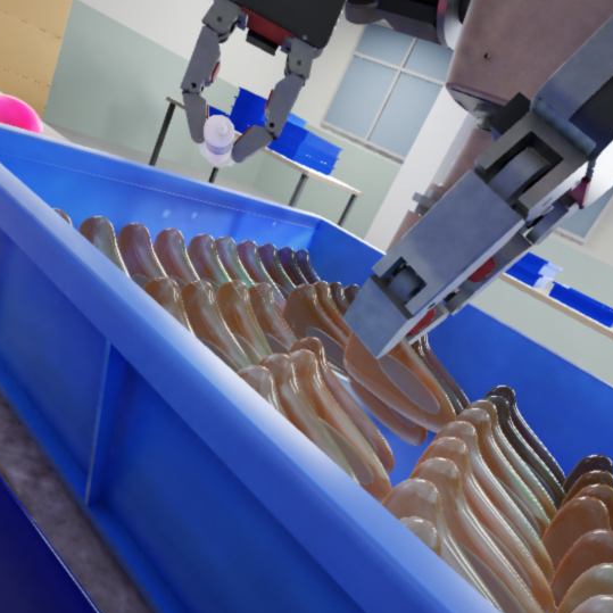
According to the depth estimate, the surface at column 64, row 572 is 12.6 cm from the camera.
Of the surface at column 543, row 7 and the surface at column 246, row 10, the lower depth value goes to the surface at column 246, row 10.
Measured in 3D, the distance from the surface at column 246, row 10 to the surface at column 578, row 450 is 56.3 cm.
